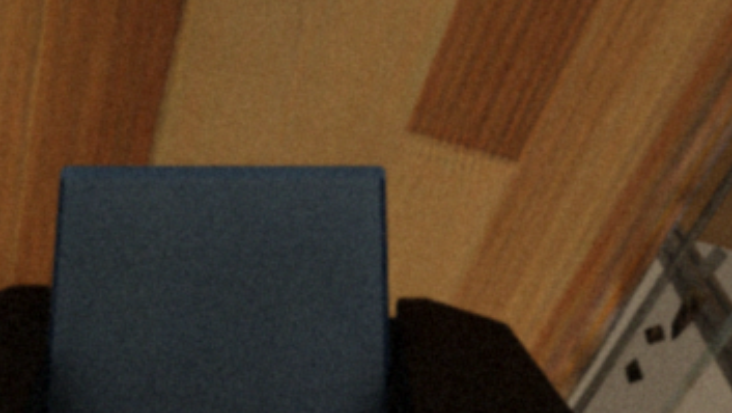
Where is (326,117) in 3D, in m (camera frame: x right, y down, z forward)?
(-0.010, -0.022, 0.211)

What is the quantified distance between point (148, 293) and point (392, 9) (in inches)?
5.42

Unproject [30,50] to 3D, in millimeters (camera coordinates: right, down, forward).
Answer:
(-80, -37, 197)

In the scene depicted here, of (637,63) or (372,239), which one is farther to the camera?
(637,63)

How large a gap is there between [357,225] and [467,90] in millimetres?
139

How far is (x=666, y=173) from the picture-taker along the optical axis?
0.735 feet

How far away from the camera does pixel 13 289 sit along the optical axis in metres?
0.079

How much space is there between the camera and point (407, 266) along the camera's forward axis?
23.6 cm

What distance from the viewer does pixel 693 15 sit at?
202mm

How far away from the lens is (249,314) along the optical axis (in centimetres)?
7.2

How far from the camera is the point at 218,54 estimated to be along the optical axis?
0.658ft

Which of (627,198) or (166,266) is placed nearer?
(166,266)

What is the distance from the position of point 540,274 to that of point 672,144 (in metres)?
0.049

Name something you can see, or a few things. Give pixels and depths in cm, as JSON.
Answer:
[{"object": "blue block", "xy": [287, 270], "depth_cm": 7.4}]

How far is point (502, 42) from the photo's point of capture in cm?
20.3

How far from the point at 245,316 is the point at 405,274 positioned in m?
0.167

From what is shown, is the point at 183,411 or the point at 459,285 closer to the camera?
the point at 183,411

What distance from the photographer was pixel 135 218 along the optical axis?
2.91 inches
